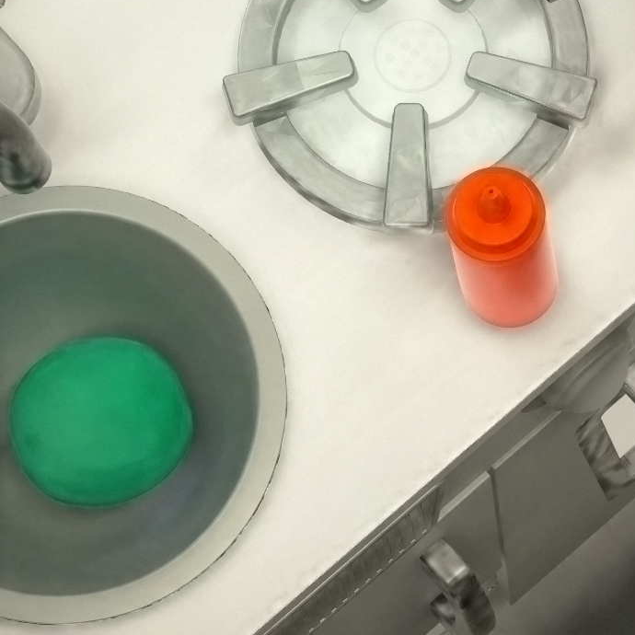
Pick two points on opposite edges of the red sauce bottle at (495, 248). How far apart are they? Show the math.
True span ≈ 3.5 cm
Endpoints: (453, 257), (550, 237)
Span in the image = sqrt((550 - 453)^2 + (257 - 237)^2) = 99 px
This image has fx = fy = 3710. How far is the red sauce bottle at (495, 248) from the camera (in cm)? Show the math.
Distance from the camera = focal length * true span / span in the image = 3710 * 3.5 / 99 = 131.2 cm
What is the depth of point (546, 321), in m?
1.366
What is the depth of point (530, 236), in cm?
128.4
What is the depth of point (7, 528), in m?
1.401
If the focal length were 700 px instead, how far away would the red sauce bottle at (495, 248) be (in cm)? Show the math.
Distance from the camera = focal length * true span / span in the image = 700 * 3.5 / 99 = 24.7 cm
